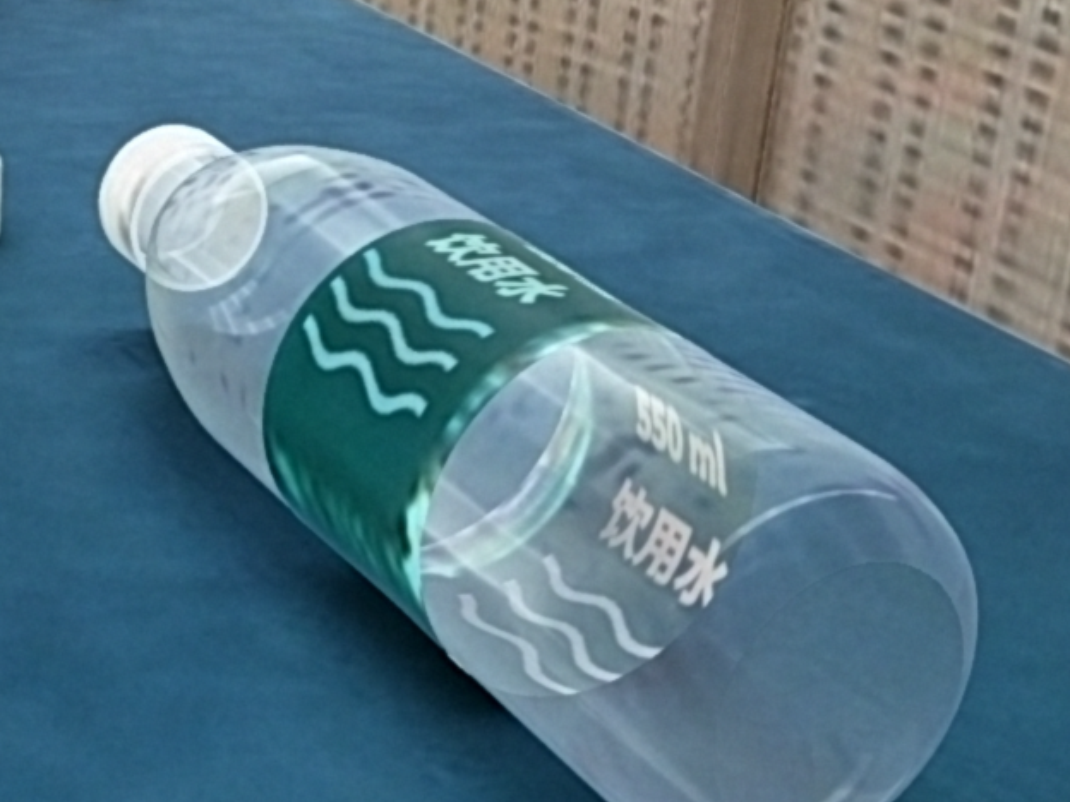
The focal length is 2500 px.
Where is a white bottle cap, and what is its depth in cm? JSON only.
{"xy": [127, 192], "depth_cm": 52.9}
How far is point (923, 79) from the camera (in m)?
0.998
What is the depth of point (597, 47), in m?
1.232
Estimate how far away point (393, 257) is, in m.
0.430
